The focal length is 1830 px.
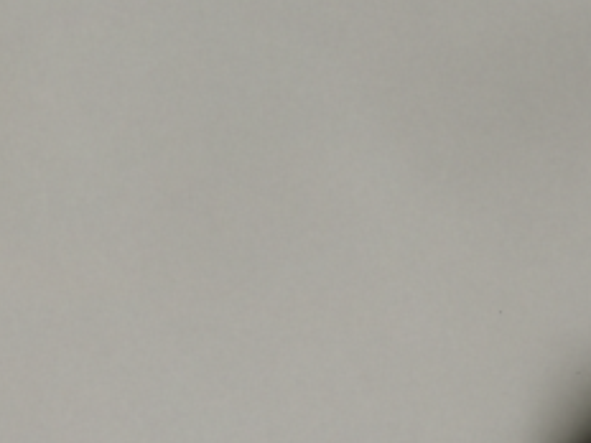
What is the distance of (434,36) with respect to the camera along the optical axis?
598mm

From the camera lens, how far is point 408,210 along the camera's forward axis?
0.583 m

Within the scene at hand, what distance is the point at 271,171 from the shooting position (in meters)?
0.575

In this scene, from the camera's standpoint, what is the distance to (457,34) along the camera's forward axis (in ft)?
1.968

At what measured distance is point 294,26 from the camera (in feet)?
1.927

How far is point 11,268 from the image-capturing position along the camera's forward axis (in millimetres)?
549

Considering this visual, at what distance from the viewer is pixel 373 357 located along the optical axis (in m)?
0.569

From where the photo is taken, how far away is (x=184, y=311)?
21.99 inches

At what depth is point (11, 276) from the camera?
548 millimetres
